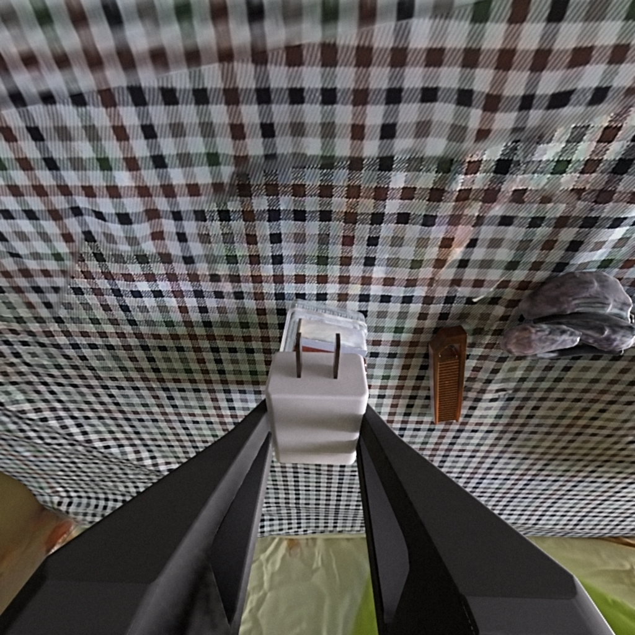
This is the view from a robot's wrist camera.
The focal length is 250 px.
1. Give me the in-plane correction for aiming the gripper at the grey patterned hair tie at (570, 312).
Right: 15 cm / up: 2 cm.
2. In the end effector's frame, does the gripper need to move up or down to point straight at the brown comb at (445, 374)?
Down.
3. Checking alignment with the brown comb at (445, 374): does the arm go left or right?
Right.
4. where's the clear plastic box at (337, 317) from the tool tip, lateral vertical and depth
Right: 1 cm / up: 1 cm / forward: 6 cm.
